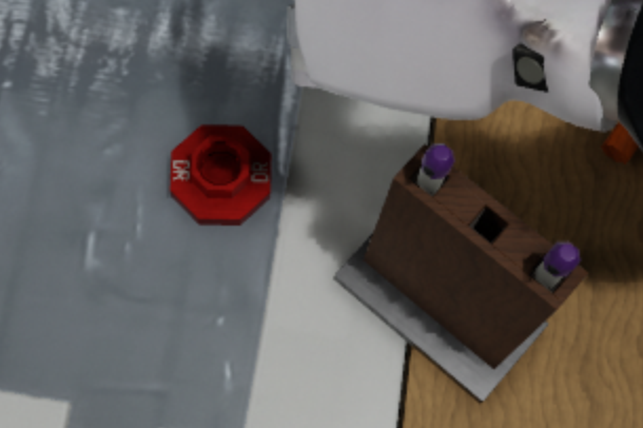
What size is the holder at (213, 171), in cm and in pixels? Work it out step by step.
Real size ≈ 5.8 cm
Edges: (221, 124), (221, 225)
Size in the image = 225 - 124 = 101 px
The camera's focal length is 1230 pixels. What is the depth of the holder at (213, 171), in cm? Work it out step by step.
Distance from the camera = focal length × real size / size in the image = 1230 × 5.8 / 101 = 70.6 cm
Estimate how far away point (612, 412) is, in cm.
63.9
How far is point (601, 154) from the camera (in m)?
0.689
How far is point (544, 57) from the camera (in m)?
0.437
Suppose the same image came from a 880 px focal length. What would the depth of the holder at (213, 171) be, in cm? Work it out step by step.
Distance from the camera = focal length × real size / size in the image = 880 × 5.8 / 101 = 50.5 cm
